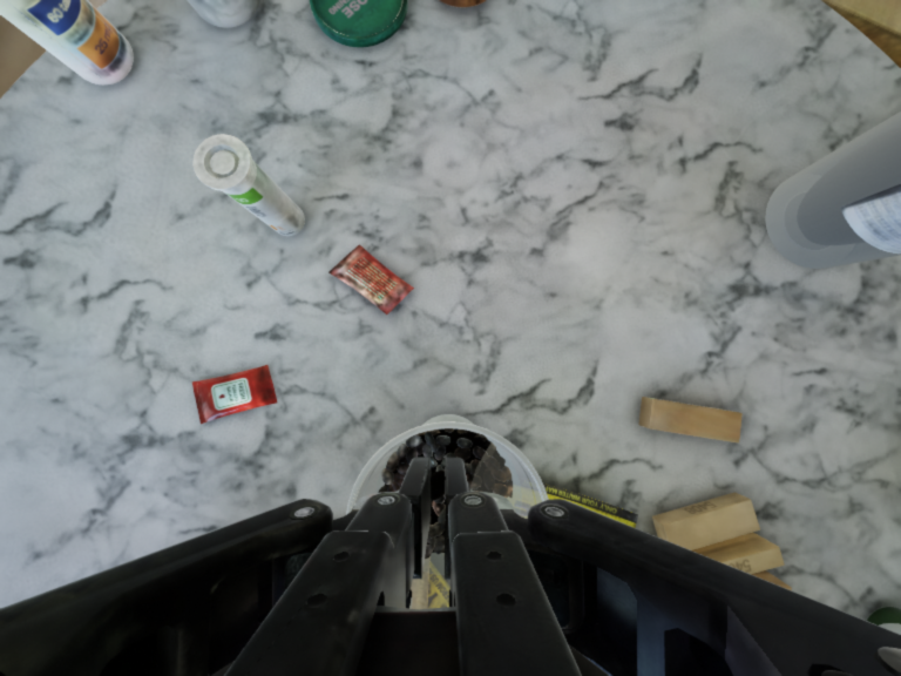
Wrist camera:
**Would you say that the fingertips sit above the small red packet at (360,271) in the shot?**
No

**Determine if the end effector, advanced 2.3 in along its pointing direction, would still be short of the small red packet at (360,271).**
Yes

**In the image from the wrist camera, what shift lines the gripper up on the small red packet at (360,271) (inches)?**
2.8 in to the left, then 4.7 in up

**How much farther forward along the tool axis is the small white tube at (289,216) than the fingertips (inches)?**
Roughly 5.0 in

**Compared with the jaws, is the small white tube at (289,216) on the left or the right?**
Left

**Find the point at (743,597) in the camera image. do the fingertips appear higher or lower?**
Higher

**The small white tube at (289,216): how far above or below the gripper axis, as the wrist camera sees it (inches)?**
6.3 in up

